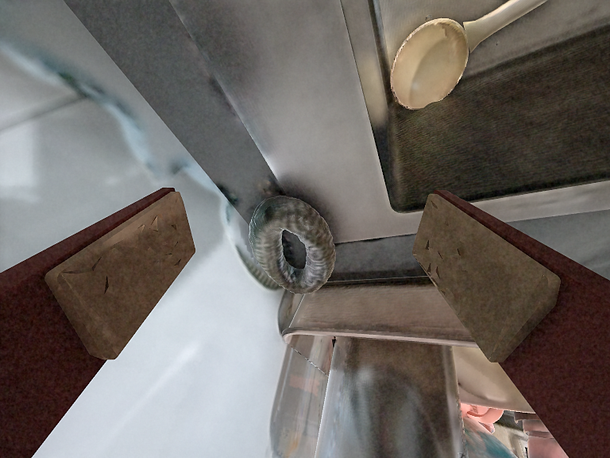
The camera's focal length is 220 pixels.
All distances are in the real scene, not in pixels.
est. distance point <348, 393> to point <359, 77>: 22.8 cm
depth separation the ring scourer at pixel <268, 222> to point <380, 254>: 4.2 cm
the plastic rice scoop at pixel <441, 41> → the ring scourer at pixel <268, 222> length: 25.3 cm
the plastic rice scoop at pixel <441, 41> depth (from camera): 22.5 cm
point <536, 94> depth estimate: 18.8 cm
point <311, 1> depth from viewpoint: 9.3 cm
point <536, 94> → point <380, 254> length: 18.5 cm
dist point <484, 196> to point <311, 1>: 14.4 cm
